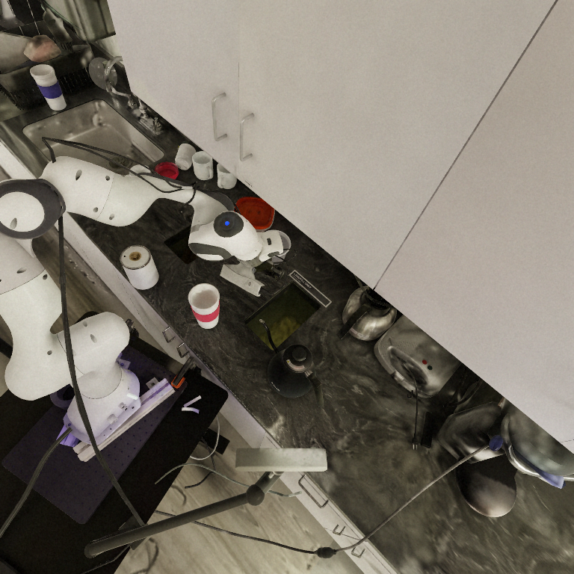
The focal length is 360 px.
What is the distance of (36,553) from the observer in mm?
934

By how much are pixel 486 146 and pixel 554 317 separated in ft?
0.866

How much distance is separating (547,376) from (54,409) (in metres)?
1.269

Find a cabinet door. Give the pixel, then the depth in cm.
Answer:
(181, 74), 80.6 cm

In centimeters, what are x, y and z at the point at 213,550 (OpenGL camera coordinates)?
(-32.1, -115.0, -157.1)

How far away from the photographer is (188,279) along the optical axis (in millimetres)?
1260

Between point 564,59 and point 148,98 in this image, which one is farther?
point 148,98

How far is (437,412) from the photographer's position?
3.660ft

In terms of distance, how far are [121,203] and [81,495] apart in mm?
822

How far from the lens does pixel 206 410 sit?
116.2cm

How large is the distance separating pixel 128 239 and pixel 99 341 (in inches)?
24.63

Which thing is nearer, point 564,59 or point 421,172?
point 564,59

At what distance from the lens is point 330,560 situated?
1.597 metres

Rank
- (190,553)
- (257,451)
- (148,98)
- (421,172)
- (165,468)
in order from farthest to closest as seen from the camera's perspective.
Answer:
1. (190,553)
2. (165,468)
3. (148,98)
4. (257,451)
5. (421,172)

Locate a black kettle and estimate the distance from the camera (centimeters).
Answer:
(288, 378), 101.1 centimeters

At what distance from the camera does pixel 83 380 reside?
0.880m

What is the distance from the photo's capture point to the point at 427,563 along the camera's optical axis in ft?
3.004

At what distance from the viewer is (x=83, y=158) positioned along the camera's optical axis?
1.700m

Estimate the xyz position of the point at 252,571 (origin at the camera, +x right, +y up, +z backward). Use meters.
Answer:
(-0.150, -1.224, -1.549)
